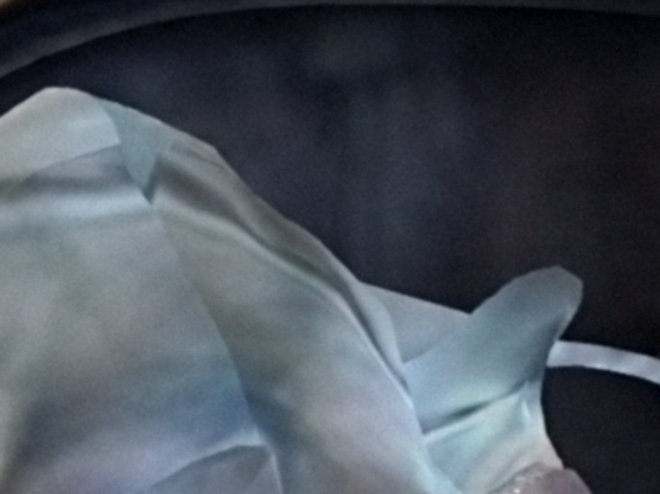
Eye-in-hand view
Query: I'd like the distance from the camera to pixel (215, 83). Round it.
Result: 29 centimetres.
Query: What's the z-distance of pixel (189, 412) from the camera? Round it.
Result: 13 centimetres.
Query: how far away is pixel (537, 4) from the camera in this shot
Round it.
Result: 28 centimetres.
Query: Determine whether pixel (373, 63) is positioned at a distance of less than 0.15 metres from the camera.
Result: No.
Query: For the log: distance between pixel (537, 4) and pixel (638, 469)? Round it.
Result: 10 centimetres.
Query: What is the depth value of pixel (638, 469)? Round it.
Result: 29 centimetres.
